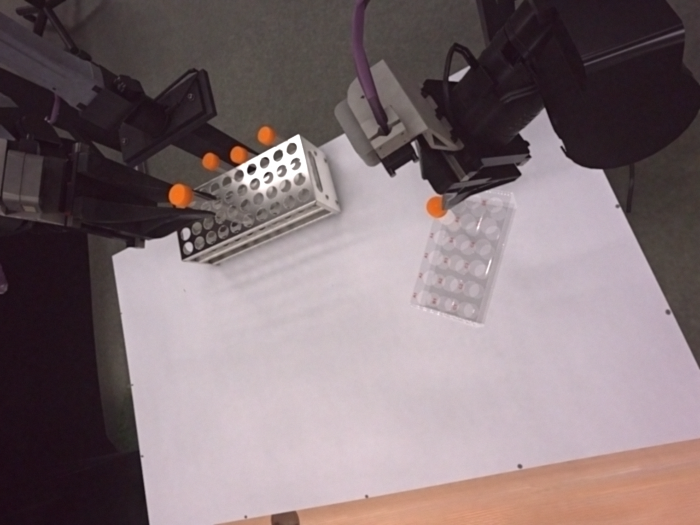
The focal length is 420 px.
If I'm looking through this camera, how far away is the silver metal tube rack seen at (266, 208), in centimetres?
58.6 centimeters
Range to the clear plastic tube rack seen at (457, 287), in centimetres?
46.6 centimeters
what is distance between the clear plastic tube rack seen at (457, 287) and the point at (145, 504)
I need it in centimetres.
166.7 centimeters
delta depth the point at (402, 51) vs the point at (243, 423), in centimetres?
70.6 centimeters
